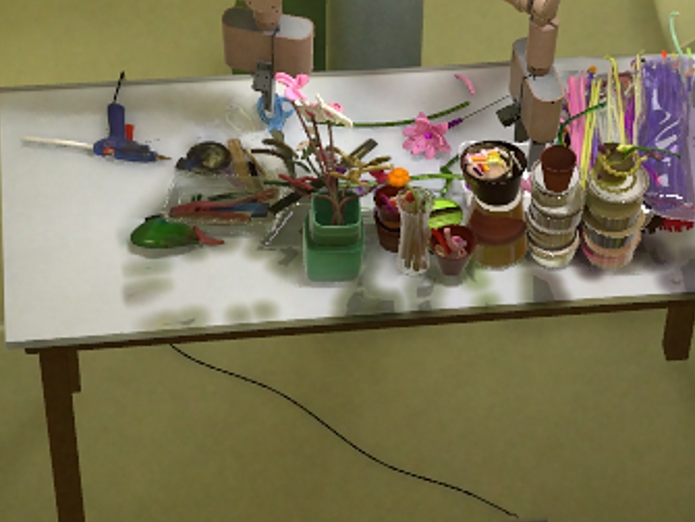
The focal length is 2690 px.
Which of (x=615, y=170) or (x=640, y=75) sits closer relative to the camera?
(x=615, y=170)

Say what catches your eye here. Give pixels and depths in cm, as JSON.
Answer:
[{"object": "stacked round tubs", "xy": [631, 216], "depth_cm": 430.4}, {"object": "pink flower", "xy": [422, 143], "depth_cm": 455.3}]

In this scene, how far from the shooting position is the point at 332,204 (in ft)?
14.101

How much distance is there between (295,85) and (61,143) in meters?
0.455

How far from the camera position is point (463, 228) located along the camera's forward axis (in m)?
4.368

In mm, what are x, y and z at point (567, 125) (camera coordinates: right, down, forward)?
(370, -229, 4528)

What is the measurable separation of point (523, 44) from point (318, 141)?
0.368 meters

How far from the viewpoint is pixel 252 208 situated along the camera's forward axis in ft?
14.560

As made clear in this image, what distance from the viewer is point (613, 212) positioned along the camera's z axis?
4.283 meters

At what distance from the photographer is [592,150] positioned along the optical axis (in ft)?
14.755

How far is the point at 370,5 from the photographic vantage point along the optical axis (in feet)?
15.644

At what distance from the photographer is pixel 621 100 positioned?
449.8cm

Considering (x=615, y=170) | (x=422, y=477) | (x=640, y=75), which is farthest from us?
(x=422, y=477)

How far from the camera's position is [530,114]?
169.49 inches

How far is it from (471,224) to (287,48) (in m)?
0.419

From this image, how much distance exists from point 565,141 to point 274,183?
50.7 centimetres

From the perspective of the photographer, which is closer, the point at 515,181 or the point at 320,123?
the point at 515,181

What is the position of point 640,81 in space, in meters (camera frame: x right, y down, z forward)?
(0.493, -0.302, 4.526)
